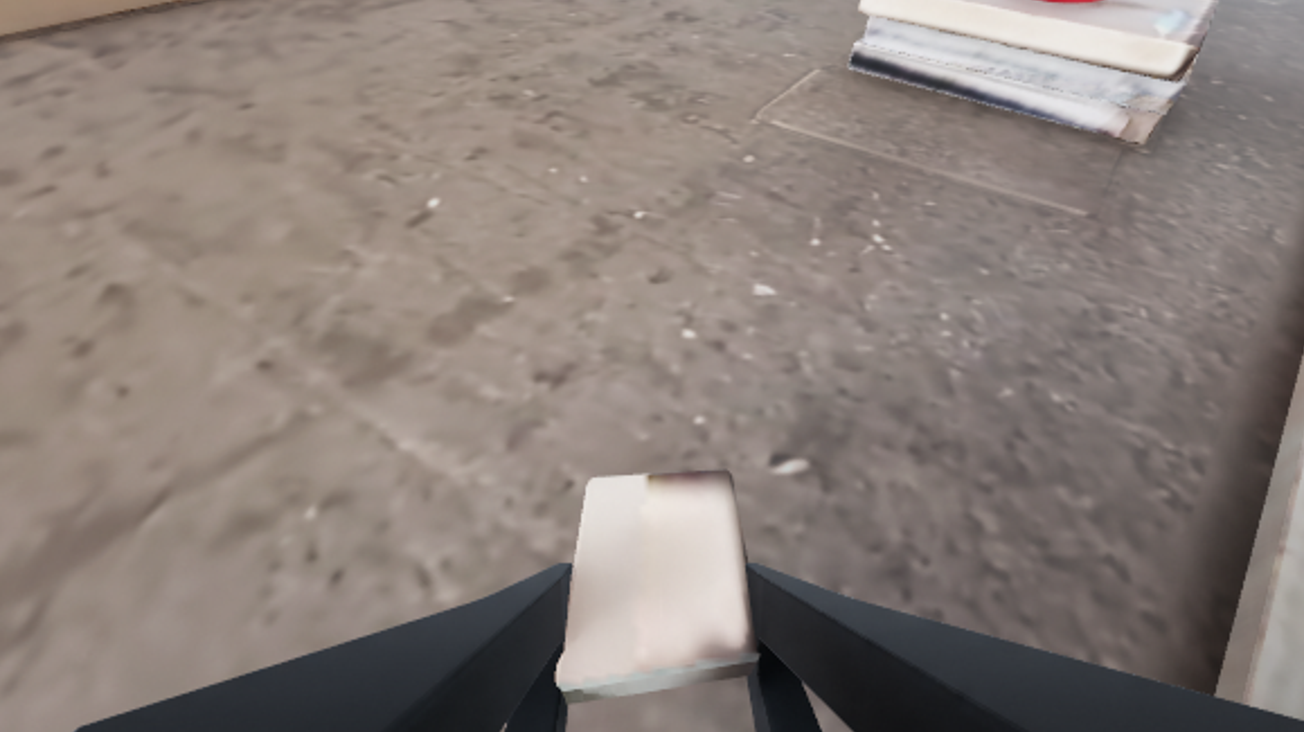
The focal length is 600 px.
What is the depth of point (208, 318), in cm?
22.5
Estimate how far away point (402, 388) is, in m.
0.200
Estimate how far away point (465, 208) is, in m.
0.271
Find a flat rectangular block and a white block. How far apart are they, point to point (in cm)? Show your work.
Flat rectangular block: at (1136, 127), depth ~ 29.0 cm
White block: at (685, 625), depth ~ 9.5 cm
Offset across the image ~ 28.9 cm
Depth offset = 29.0 - 9.5 = 19.5 cm
Straight-line distance = sqrt(offset across the image**2 + depth offset**2) = sqrt(28.9**2 + 19.5**2) = 34.9 cm
